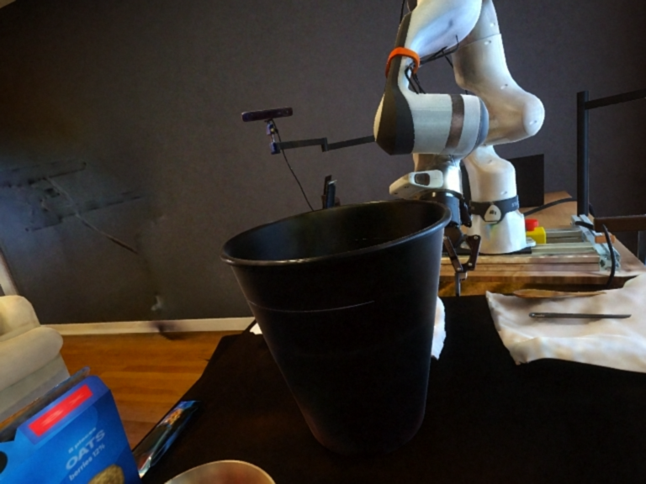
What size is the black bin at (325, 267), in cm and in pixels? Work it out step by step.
Physical span ≈ 31.9 cm
Edge pixels: (309, 426), (339, 206)
Span in pixels = sqrt((339 - 309)^2 + (426 - 206)^2) = 222 px
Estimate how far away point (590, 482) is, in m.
0.322
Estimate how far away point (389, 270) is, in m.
0.295
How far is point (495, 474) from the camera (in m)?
0.347
